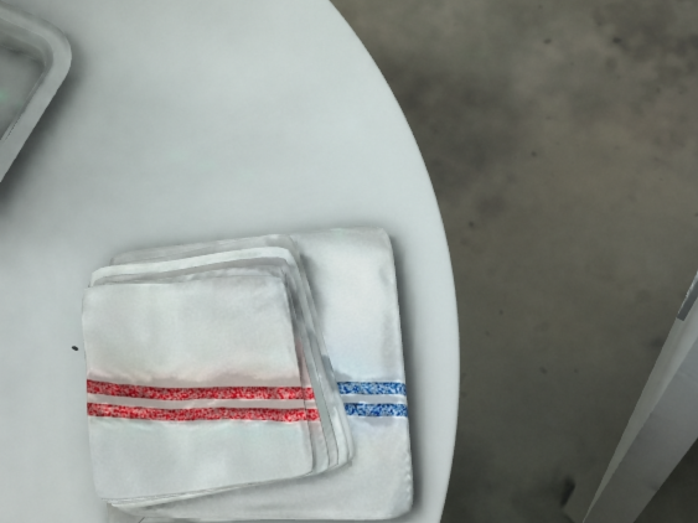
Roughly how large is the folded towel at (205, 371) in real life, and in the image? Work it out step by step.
Physical size ≈ 16.0 cm
Endpoints: (86, 394), (327, 348)
Size in the image = √((327 - 86)² + (394 - 348)²) = 245 px
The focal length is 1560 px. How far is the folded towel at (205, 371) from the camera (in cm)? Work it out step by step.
Distance from the camera = focal length × physical size / size in the image = 1560 × 16.0 / 245 = 101.9 cm
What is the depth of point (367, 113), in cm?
113.7
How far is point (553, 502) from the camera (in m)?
1.760
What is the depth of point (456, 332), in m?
1.080
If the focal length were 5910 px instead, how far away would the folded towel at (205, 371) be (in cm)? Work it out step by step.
Distance from the camera = focal length × physical size / size in the image = 5910 × 16.0 / 245 = 386.0 cm
